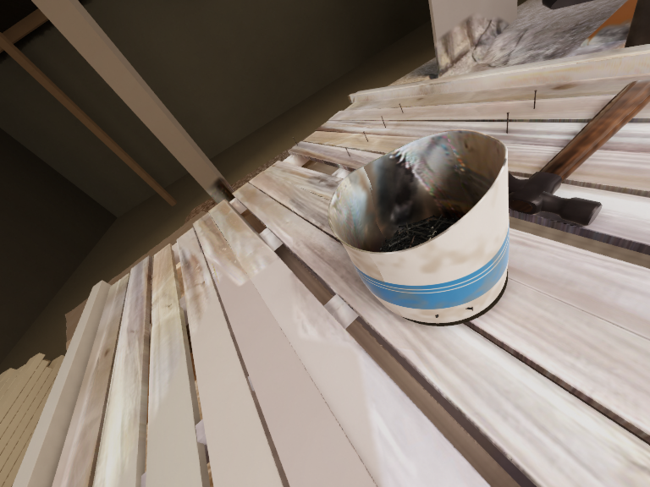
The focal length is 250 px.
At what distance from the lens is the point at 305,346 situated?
1.091 ft

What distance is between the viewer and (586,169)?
32.6 centimetres

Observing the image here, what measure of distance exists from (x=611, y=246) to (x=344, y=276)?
0.38 meters

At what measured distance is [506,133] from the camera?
44.8 cm

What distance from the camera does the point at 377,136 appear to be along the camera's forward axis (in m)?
0.67

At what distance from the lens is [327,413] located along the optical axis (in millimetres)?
264

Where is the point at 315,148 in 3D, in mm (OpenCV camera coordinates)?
(-32, -316, 820)

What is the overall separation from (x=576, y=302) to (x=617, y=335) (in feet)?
0.12

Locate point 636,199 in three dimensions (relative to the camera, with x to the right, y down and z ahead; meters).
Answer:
(0.346, -0.049, 0.274)

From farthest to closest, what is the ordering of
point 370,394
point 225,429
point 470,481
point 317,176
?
point 317,176 → point 225,429 → point 370,394 → point 470,481

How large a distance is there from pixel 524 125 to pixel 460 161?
29.3 cm

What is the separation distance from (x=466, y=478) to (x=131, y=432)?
439mm

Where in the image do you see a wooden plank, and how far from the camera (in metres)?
(528, 412), 0.199 metres

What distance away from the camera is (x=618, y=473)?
163mm

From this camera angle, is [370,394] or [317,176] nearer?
[370,394]

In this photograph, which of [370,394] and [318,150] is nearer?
[370,394]

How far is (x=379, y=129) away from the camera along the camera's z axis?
700 mm

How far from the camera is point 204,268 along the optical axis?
23.93 inches
